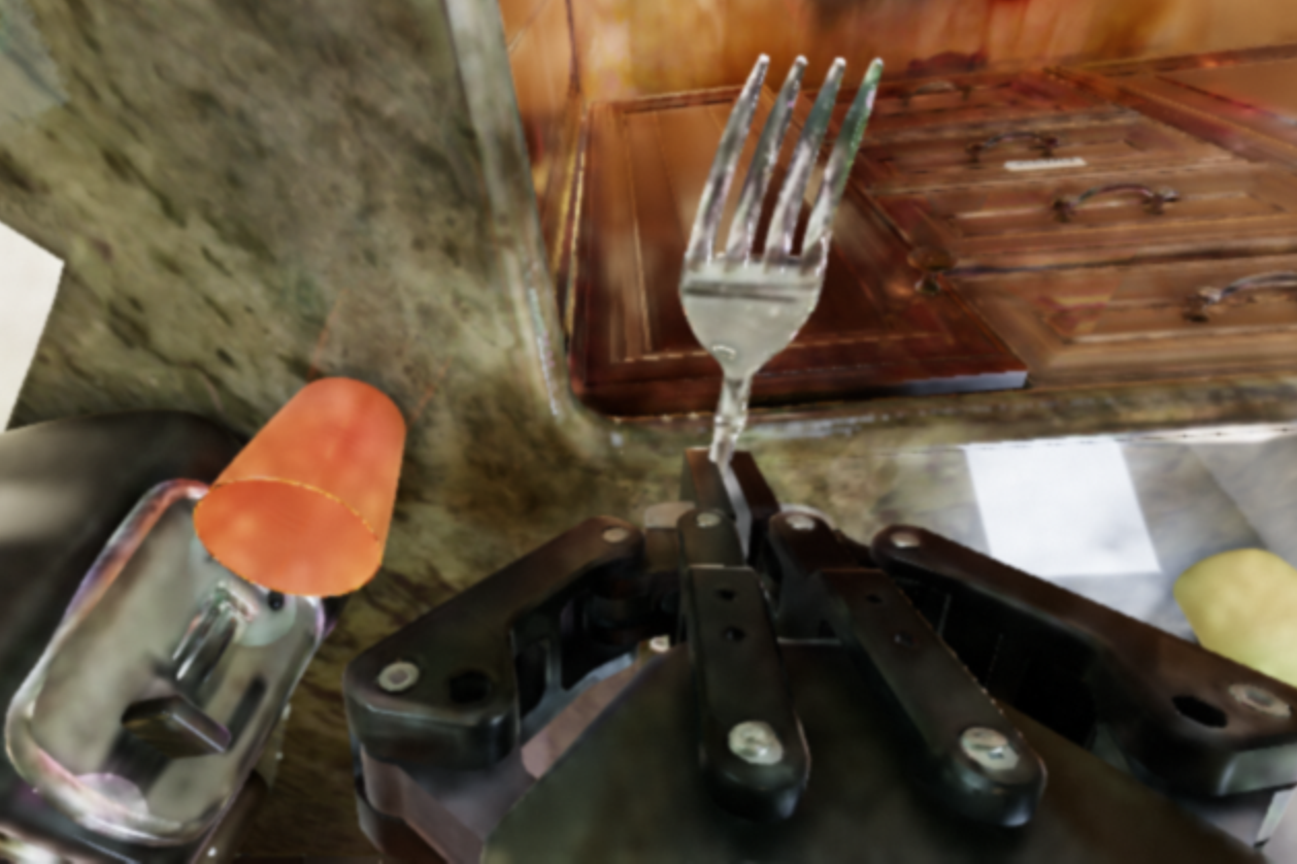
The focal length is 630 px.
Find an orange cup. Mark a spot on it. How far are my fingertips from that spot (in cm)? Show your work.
Where the fingertips would meet: at (711, 483), depth ≈ 17.0 cm
Orange cup: at (335, 450), depth ≈ 26.7 cm
Forward = object depth - fingertip depth = 26.7 - 17.0 = 9.7 cm
Right of the fingertips ≈ -14.0 cm
Down from the fingertips ≈ -0.4 cm
Straight-line distance = √(forward² + right² + down²) = √(9.7² + (-14.0)² + (-0.4)²) = 17.0 cm
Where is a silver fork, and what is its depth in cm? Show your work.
Position in the image: (749, 310)
Edges: (690, 238), (822, 275)
Size in pixels = √((822 - 690)² + (275 - 238)²) = 137 px
Actual size ≈ 2.9 cm
Distance = focal length × actual size / size in pixels = 630 × 2.9 / 137 = 13.3 cm
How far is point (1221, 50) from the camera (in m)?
0.895
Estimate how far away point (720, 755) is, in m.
0.067
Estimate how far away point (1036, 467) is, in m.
0.346
